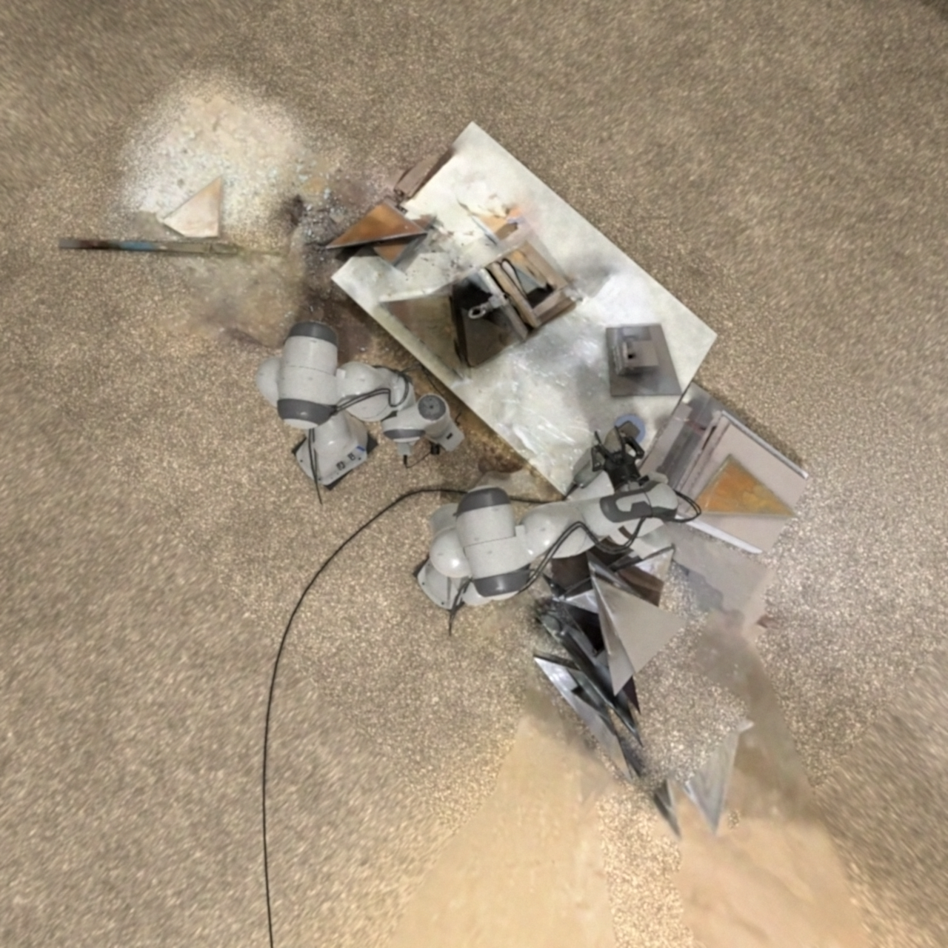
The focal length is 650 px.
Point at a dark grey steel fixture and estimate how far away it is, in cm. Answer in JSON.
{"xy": [646, 347], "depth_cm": 192.7}
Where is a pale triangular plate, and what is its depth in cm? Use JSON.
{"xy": [204, 223], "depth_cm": 208.1}
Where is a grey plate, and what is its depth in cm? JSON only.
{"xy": [758, 462], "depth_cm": 183.0}
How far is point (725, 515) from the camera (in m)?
1.80
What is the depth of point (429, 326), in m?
2.01
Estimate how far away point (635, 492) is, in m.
1.37
